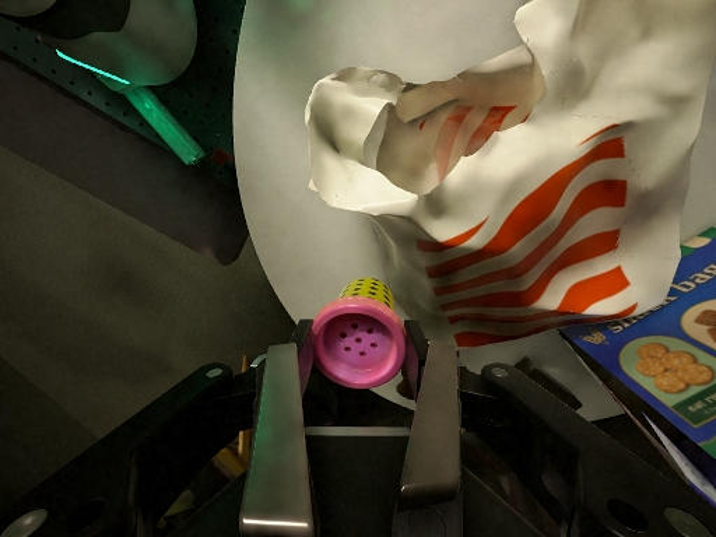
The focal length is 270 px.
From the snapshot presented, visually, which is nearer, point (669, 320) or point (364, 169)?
point (364, 169)

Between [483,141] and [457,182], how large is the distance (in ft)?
0.524

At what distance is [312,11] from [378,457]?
41.5 centimetres

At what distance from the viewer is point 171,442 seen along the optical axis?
7.5cm

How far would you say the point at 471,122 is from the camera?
33.6 cm

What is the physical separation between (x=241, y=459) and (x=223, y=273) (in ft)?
3.263

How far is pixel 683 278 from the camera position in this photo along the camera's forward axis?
0.352 metres

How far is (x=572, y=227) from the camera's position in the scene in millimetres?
304

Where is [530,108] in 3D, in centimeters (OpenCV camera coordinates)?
(20.4, -18.9, 32.0)

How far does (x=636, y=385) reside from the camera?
0.311 m

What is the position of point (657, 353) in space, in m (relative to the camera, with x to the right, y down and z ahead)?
(0.350, 0.099, 0.317)

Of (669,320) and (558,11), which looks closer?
(558,11)

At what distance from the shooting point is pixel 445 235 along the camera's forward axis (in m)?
0.243

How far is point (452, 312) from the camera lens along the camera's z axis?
1.253 ft

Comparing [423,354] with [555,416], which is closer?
[555,416]

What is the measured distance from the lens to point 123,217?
1.487m

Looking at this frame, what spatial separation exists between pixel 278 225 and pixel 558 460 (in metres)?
0.378

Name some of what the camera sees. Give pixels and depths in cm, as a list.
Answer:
- white bag (532, 158): 24.2 cm
